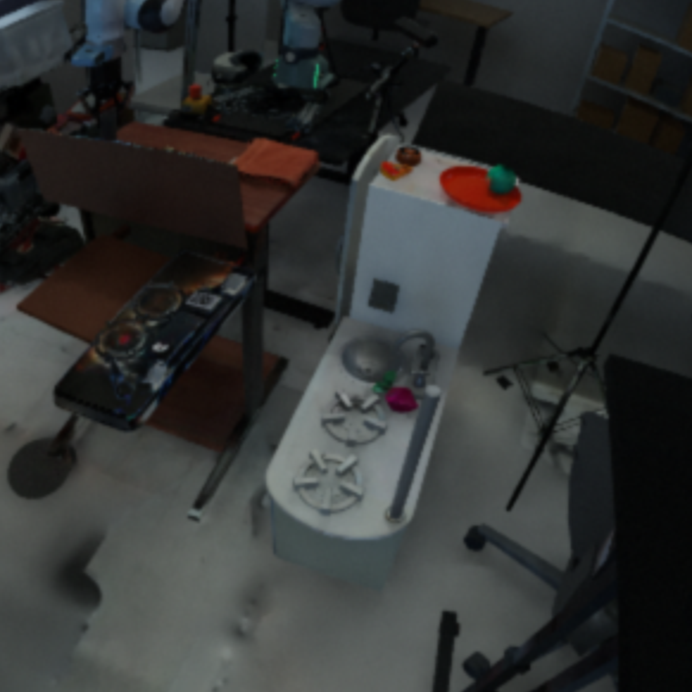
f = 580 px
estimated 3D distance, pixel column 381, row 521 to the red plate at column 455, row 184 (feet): 2.4
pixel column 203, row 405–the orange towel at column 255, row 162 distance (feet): 2.4
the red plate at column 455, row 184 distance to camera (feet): 4.1
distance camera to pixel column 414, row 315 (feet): 4.6
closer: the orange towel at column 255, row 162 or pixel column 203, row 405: orange towel at column 255, row 162
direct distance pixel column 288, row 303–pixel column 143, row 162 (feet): 3.3
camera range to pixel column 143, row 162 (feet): 3.7
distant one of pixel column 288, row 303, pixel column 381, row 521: pixel column 288, row 303
